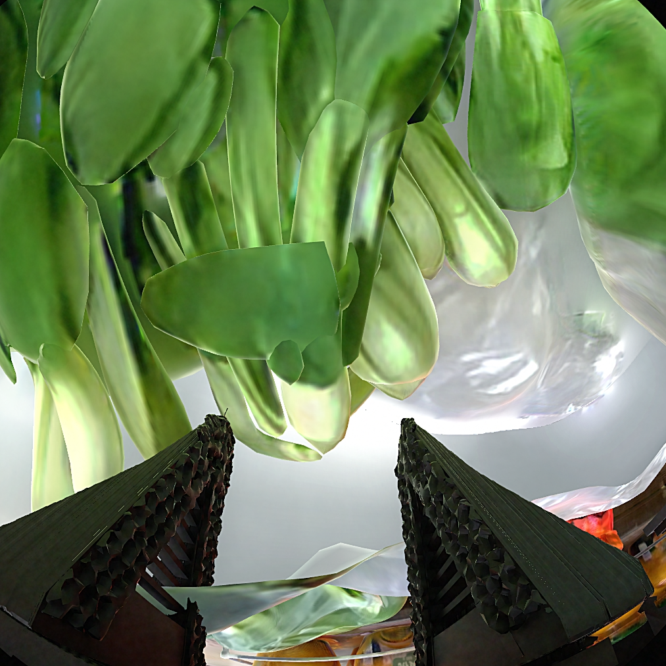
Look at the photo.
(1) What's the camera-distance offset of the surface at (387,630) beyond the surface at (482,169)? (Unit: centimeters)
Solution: 13 cm
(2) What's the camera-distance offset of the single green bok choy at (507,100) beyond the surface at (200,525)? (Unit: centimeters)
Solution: 4 cm
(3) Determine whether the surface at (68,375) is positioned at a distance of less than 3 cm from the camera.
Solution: no
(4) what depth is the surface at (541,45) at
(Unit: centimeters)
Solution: 9 cm
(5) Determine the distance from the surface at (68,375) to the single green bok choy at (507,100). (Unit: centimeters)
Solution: 19 cm
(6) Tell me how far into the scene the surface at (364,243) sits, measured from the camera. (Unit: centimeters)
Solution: 9 cm
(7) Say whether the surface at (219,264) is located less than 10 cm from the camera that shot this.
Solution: yes
